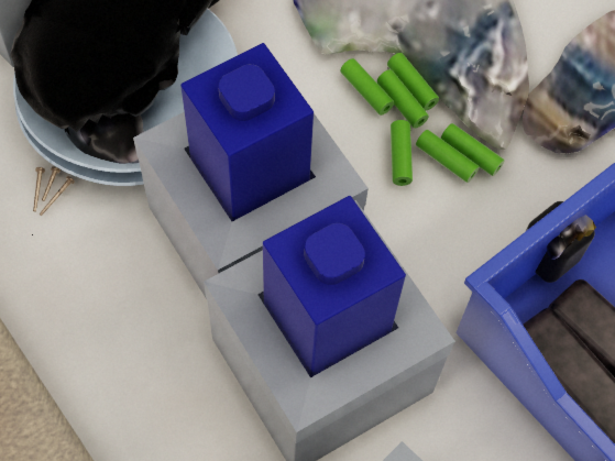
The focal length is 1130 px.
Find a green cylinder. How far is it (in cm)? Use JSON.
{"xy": [401, 131], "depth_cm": 69.0}
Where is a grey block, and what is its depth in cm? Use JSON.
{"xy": [255, 354], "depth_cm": 55.8}
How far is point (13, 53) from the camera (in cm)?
68.7
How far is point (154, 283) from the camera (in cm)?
66.3
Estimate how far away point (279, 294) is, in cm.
53.3
